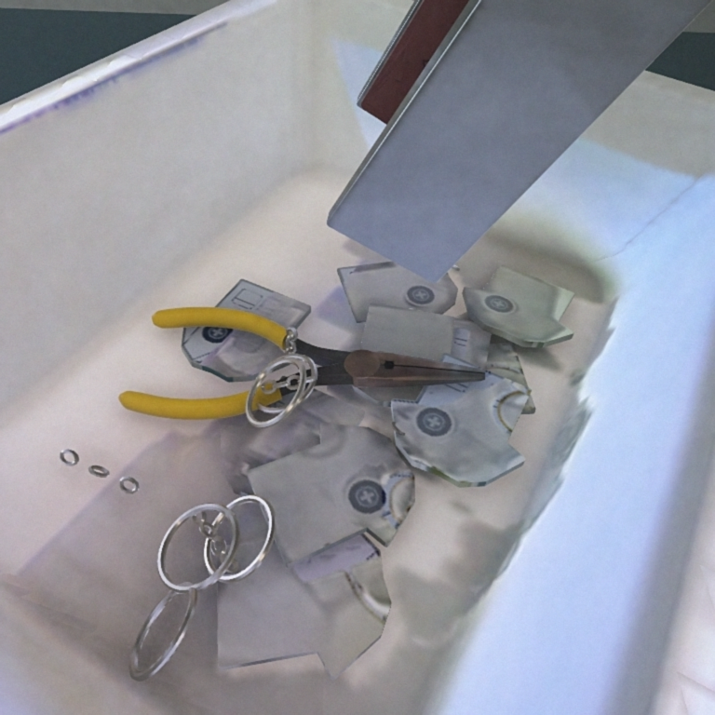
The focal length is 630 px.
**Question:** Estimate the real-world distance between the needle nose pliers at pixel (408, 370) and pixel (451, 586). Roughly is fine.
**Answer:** 8 cm

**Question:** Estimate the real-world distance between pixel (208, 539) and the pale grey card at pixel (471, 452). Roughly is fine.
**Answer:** 9 cm

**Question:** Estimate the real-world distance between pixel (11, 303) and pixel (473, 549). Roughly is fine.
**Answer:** 18 cm

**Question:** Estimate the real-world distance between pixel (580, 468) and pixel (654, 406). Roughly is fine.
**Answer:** 3 cm

